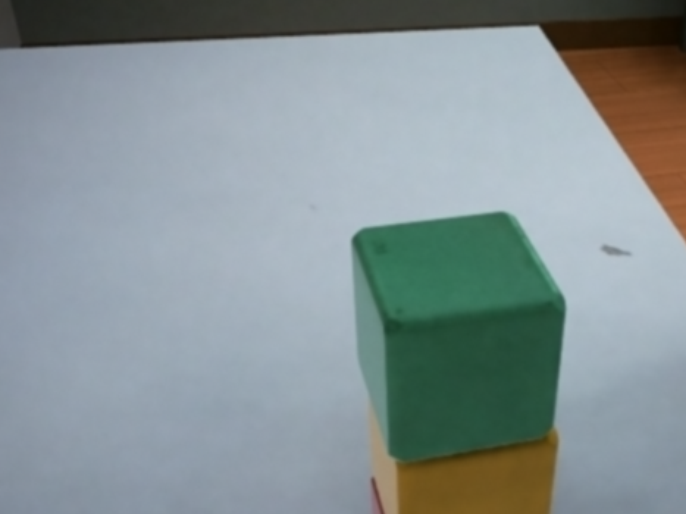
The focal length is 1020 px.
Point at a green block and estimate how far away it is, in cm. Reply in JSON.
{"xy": [460, 337], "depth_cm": 25.5}
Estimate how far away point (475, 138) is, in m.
0.64
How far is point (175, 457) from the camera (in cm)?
41.2
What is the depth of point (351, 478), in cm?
40.7
